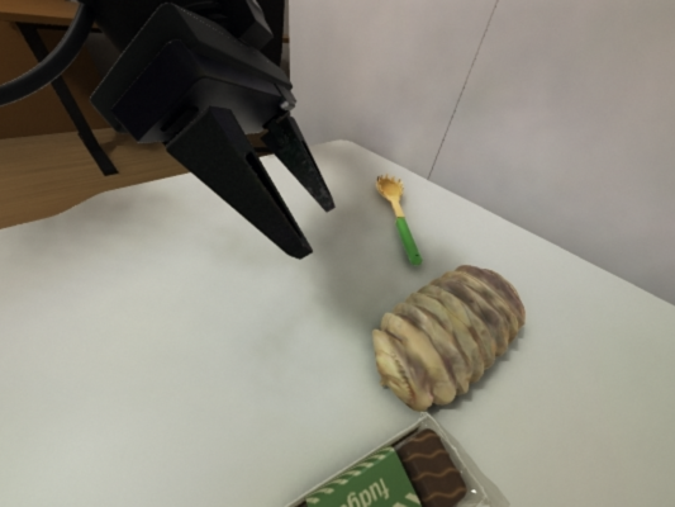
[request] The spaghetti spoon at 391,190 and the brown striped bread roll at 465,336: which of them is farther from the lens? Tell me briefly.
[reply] The spaghetti spoon is further.
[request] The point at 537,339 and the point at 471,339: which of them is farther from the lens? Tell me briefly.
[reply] The point at 537,339 is further.
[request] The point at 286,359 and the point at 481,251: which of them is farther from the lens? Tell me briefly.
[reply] The point at 481,251 is further.
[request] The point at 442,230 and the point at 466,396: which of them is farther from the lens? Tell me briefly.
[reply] The point at 442,230 is further.
